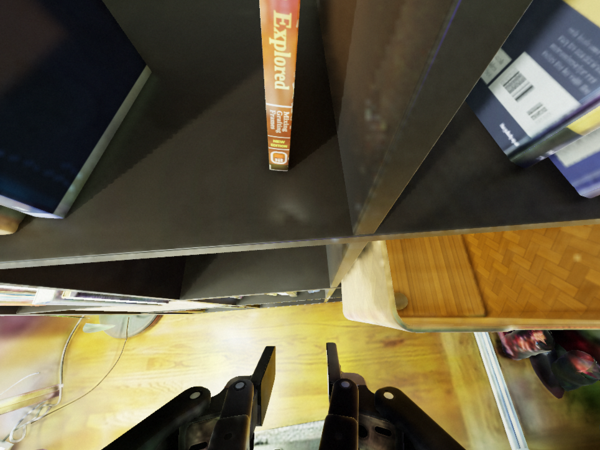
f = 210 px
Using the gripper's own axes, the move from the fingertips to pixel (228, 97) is 8.1 cm left, 22.5 cm up and 6.0 cm forward.
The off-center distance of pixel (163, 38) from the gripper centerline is 17.7 cm left.
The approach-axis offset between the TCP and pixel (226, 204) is 1.8 cm.
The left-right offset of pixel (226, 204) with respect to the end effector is 6.2 cm left.
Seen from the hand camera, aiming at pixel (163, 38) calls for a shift up.
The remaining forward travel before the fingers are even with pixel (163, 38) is 9.5 cm.
